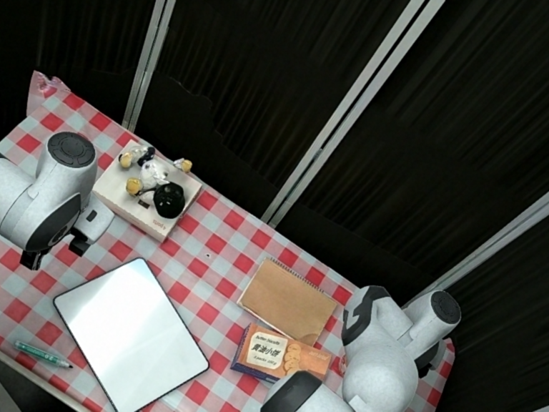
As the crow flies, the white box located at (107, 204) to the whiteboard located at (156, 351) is 0.36 meters.
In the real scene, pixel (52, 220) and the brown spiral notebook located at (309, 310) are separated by 0.87 meters, point to point.
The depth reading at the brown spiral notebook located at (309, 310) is 1.85 meters.
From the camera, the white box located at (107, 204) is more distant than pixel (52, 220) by 0.69 meters.
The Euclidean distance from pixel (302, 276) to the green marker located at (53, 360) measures 0.62 meters.
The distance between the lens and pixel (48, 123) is 1.86 meters.
